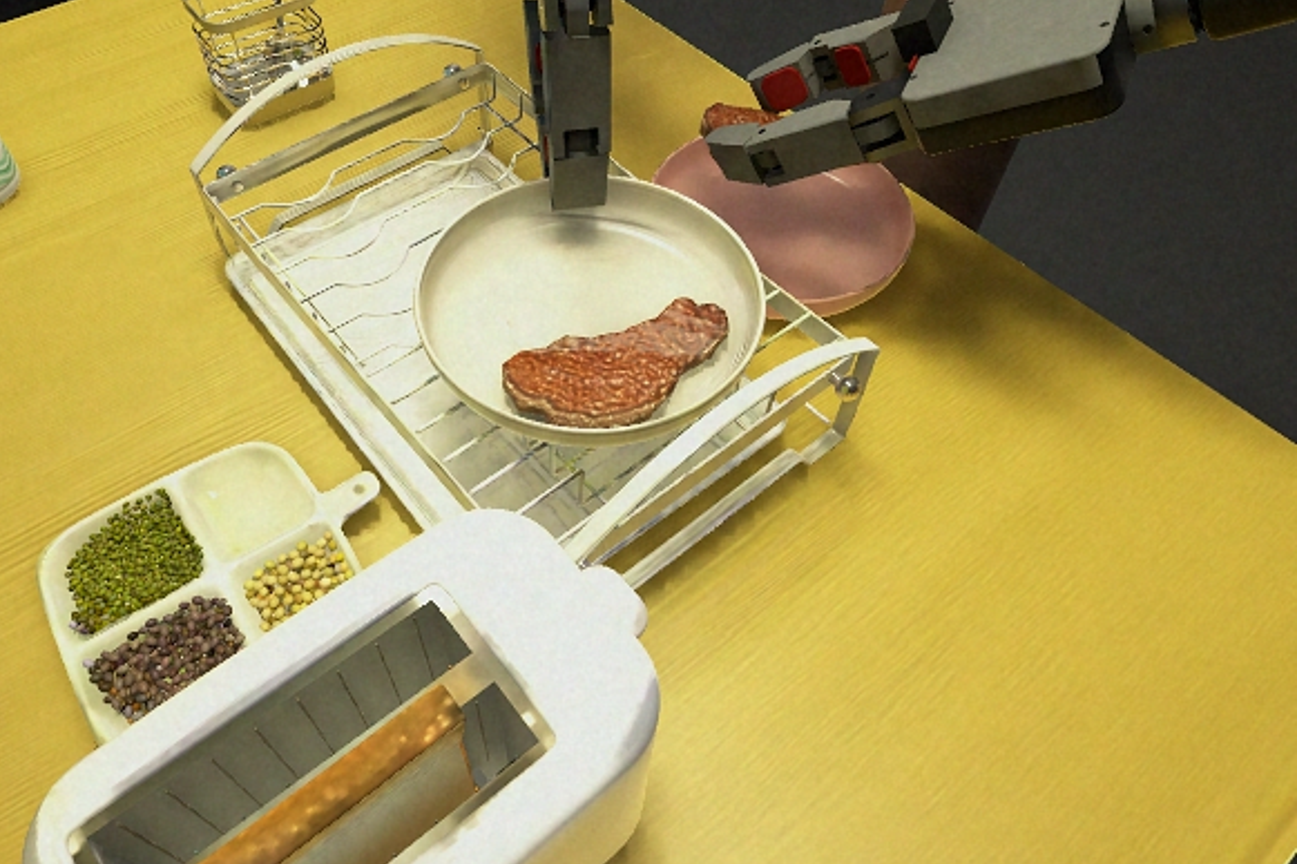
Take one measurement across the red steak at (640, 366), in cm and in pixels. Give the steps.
Physical size ≈ 13.6 cm
Endpoints: (515, 409), (727, 338)
Size in the image = √((727 - 515)² + (409 - 338)²) = 224 px
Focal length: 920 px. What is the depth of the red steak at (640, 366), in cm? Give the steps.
Depth = focal length × physical size / size in the image = 920 × 13.6 / 224 = 55.9 cm
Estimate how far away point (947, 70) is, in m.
0.548
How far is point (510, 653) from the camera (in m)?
0.368
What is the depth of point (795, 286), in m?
0.718
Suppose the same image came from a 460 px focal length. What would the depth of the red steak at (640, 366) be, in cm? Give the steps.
Depth = focal length × physical size / size in the image = 460 × 13.6 / 224 = 27.9 cm
